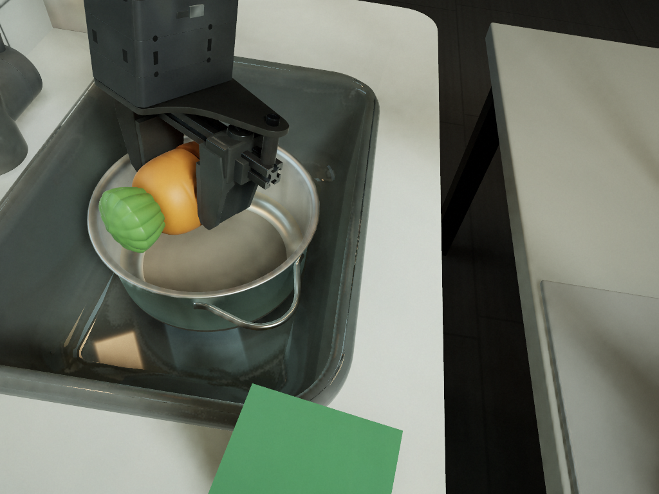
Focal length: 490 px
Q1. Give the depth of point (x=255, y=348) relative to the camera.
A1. 27.1 centimetres.

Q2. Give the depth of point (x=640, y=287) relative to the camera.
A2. 40.3 centimetres.

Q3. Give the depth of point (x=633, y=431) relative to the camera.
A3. 32.0 centimetres.

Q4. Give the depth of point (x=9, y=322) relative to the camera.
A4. 23.3 centimetres.

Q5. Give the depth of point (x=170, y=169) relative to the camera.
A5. 21.5 centimetres.

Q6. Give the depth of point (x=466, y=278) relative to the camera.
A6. 93.1 centimetres.

